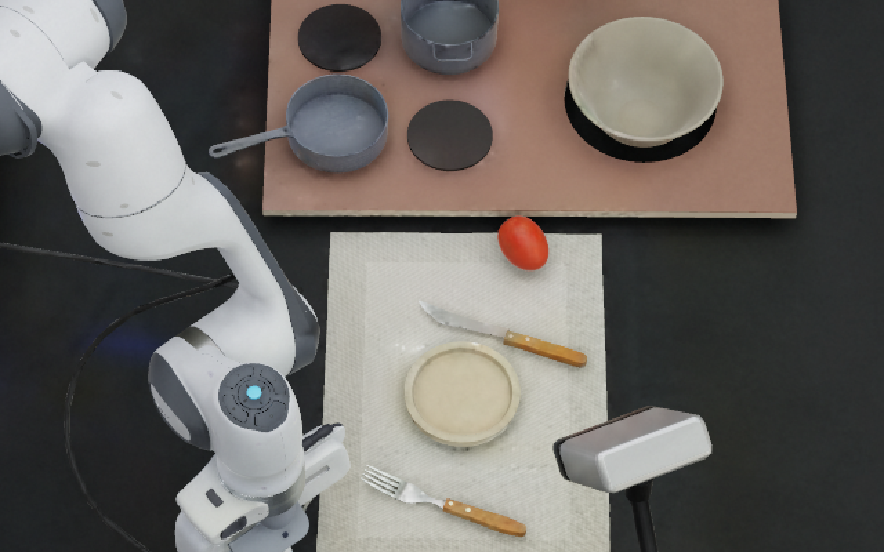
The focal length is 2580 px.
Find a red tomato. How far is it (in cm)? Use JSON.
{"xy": [529, 242], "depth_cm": 291.0}
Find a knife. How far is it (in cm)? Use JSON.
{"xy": [555, 353], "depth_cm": 287.3}
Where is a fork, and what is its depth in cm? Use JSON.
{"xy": [409, 491], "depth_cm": 279.1}
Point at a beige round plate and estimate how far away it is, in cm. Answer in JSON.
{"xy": [473, 396], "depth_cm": 284.8}
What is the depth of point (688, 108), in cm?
304.1
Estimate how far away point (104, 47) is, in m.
2.395
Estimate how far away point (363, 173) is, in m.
2.972
